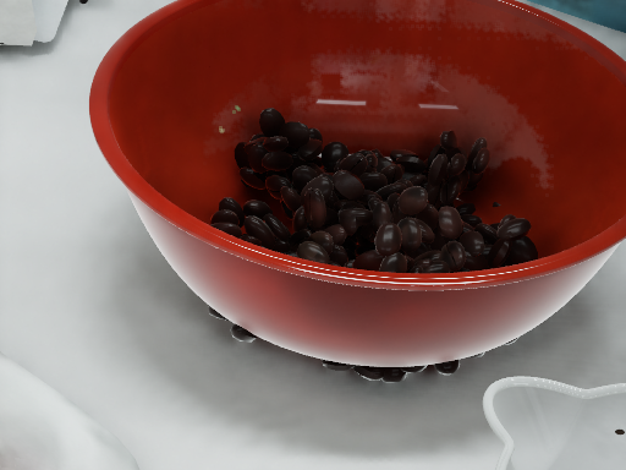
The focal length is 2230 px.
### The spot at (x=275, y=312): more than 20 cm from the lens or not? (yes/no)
yes

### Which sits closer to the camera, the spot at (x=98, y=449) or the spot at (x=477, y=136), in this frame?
the spot at (x=98, y=449)

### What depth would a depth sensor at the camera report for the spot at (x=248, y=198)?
66.8 cm

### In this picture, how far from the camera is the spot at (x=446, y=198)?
65.6 cm

